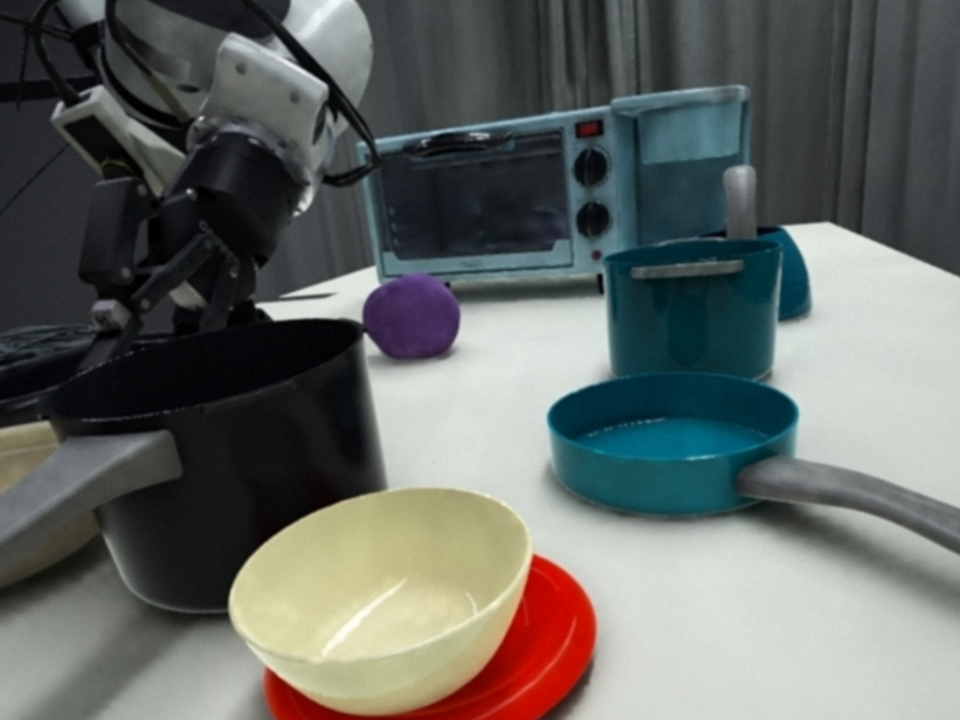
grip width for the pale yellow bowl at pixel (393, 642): 7.5 centimetres
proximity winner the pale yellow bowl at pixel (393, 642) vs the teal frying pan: the pale yellow bowl
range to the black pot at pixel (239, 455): 21.2 centimetres
